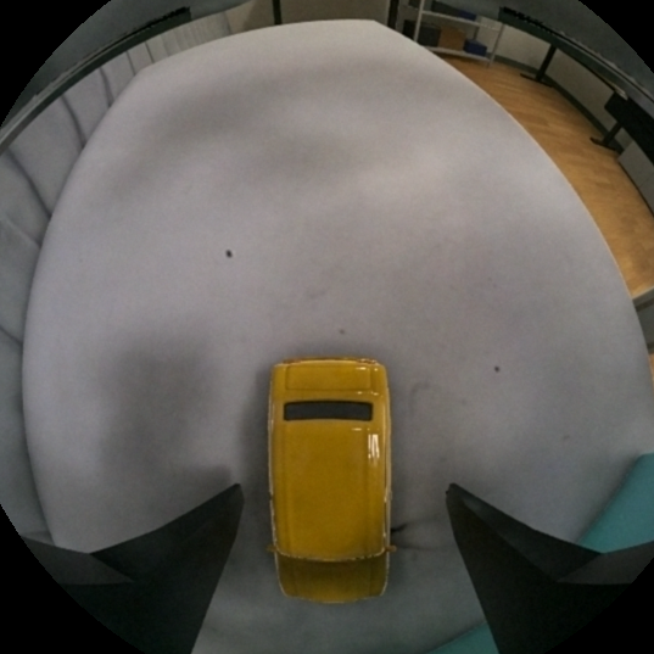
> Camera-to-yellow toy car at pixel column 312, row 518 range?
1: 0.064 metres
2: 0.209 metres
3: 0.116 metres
1: 0.064 metres
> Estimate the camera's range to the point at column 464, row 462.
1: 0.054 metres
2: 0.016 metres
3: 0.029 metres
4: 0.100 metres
4: 0.100 metres
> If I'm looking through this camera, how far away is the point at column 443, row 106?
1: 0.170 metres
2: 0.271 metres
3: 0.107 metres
1: 0.170 metres
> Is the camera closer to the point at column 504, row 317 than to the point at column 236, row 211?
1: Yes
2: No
1: Yes
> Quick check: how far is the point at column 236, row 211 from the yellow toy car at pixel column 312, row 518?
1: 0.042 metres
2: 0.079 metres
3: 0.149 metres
3: 0.149 metres
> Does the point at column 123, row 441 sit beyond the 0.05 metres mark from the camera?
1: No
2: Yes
2: Yes
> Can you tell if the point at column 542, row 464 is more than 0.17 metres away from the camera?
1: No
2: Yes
1: No
